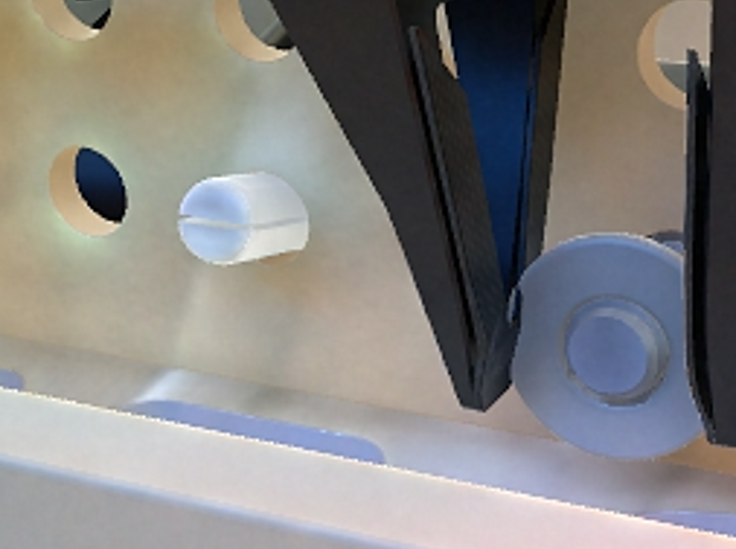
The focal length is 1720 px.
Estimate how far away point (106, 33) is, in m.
0.281
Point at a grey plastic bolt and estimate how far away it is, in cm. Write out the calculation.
Position in the image: (594, 352)
Edges: (577, 311), (650, 383)
Size in pixels = √((650 − 577)² + (383 − 311)²) = 103 px
Actual size ≈ 1.4 cm
Depth = focal length × actual size / size in pixels = 1720 × 1.4 / 103 = 23.4 cm
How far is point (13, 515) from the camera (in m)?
0.142
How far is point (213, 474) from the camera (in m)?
0.133
